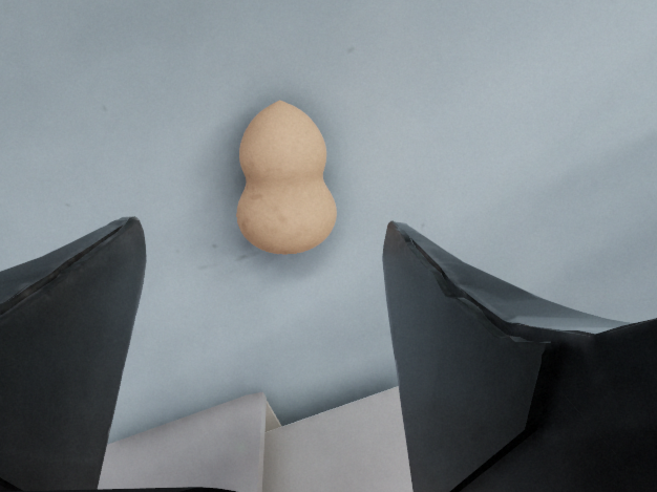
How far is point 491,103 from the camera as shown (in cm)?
22.8

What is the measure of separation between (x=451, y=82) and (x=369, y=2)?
0.045 meters

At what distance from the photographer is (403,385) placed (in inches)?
5.03

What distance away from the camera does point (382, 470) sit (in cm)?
23.9

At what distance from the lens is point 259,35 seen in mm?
211

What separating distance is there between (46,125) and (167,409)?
0.149 meters

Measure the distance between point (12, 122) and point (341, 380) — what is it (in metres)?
0.187

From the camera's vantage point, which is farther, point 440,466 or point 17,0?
point 17,0

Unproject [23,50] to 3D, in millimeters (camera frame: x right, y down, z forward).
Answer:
(-112, -72, 208)

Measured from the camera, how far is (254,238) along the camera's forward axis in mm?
212

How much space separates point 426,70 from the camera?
0.724ft

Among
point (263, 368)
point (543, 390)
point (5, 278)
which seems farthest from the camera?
point (263, 368)

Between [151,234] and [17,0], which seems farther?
[151,234]

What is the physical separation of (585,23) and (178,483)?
255mm

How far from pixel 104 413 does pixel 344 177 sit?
0.146 metres

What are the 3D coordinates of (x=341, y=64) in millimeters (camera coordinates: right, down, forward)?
(5, -70, 218)

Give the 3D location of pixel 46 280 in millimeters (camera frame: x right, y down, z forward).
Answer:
(-46, 6, 92)

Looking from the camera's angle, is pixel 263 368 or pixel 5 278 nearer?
pixel 5 278

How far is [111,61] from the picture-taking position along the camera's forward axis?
0.212 metres

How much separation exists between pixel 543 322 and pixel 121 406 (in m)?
0.261

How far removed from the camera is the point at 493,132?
0.234m

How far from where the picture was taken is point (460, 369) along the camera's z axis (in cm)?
8.9

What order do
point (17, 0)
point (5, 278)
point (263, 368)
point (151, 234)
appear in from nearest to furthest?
point (5, 278)
point (17, 0)
point (151, 234)
point (263, 368)
